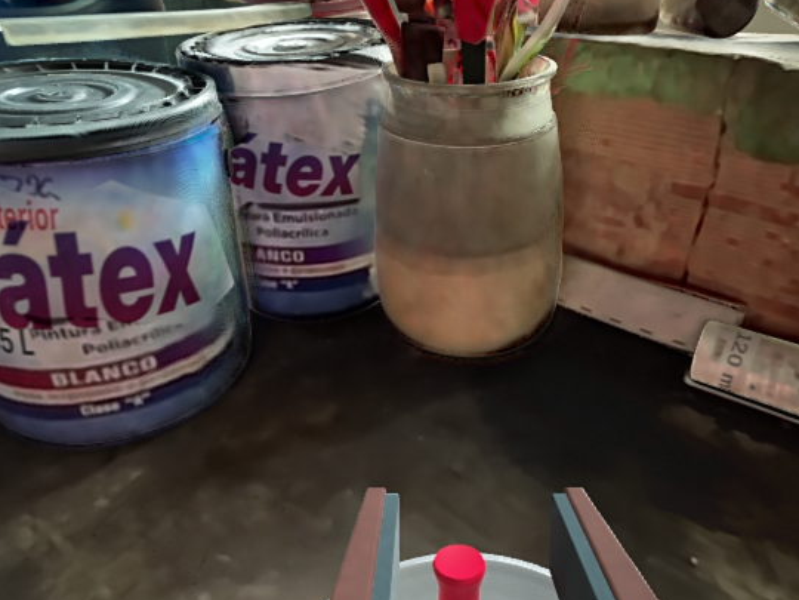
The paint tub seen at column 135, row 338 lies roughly 264 mm from the fingertips.
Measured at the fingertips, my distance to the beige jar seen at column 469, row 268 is 246 mm.
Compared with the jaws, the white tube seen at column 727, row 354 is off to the right.
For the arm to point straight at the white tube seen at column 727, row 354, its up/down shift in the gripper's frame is 27 mm down.
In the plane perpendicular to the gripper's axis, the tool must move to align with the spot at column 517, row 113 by 42 mm to the right and 121 mm up.
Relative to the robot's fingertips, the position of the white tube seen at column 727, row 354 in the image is higher.
